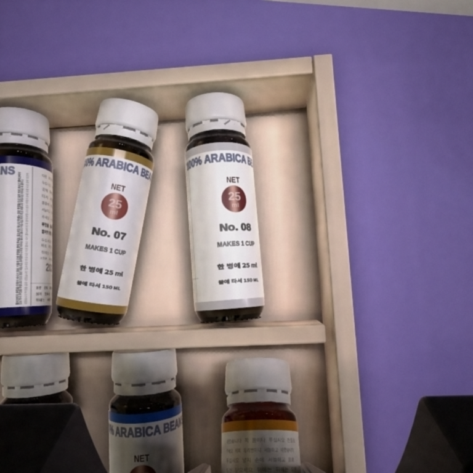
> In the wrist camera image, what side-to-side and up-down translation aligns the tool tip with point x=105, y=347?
4.9 cm left; 4.2 cm up.
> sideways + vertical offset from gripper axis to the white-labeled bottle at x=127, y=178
4.4 cm left; 9.0 cm up.
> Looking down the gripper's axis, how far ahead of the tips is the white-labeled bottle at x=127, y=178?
4.1 cm.
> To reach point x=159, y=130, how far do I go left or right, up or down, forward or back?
3.8 cm left; 10.1 cm up; 7.2 cm forward.
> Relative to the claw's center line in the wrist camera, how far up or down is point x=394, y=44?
13.3 cm up.
